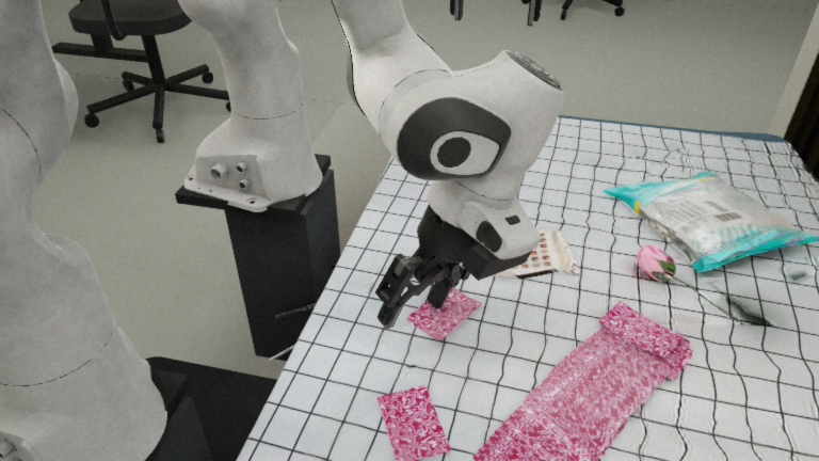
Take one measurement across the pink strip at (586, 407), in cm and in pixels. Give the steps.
True size ≈ 9.9 cm
Edges: (549, 372), (616, 435)
Size in pixels = √((616 - 549)² + (435 - 372)²) = 92 px
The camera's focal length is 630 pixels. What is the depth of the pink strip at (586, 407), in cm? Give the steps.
Distance from the camera = focal length · true size / size in pixels = 630 · 9.9 / 92 = 67.8 cm
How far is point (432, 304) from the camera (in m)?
0.812
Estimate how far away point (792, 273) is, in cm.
87.2
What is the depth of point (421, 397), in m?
0.700
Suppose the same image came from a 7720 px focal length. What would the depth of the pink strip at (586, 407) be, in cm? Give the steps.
Distance from the camera = focal length · true size / size in pixels = 7720 · 9.9 / 92 = 830.7 cm
